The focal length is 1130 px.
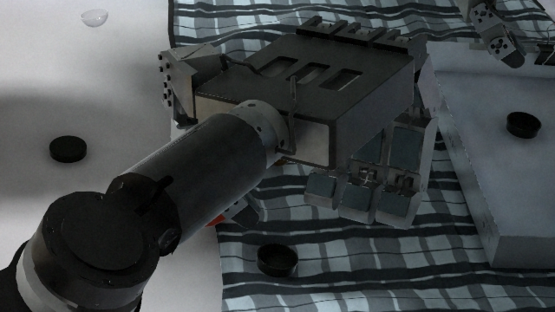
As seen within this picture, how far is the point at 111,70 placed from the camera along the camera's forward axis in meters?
1.10

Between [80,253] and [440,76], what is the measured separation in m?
0.64

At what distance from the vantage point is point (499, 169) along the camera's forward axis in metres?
1.01

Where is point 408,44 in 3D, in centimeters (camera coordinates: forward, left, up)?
(77.2, -8.9, 7.6)

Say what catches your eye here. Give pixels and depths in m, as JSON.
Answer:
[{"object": "clear half ball", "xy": [93, 21], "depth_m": 1.149}, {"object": "black cap", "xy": [275, 263], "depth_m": 0.891}]

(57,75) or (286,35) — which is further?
(57,75)

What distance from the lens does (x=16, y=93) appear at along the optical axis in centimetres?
105.9

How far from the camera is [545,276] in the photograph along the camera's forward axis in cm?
90.7

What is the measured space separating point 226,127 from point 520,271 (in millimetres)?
358

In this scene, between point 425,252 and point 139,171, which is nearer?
point 139,171

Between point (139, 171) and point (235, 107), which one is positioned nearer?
point (139, 171)

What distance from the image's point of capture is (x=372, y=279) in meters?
0.89

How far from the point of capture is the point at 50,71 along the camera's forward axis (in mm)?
1094

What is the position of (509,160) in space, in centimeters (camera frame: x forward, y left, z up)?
(102.5, -21.0, -0.4)

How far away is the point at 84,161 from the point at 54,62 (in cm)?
16.3

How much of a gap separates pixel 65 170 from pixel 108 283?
0.43m

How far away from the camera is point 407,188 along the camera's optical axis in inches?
33.25

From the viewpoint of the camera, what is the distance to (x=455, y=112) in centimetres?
107.9
